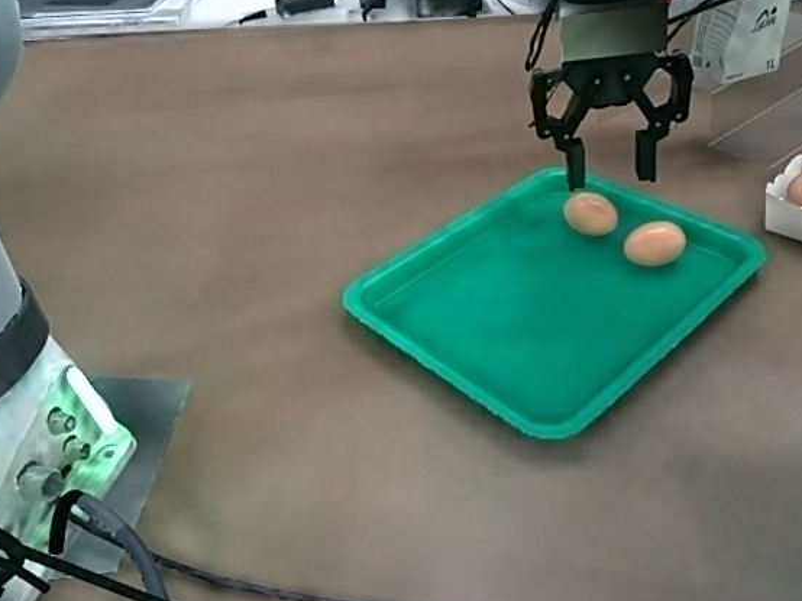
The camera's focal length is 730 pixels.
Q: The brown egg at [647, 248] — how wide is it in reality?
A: Looks like 5.5 cm.
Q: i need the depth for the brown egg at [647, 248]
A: 68.1 cm, roughly.
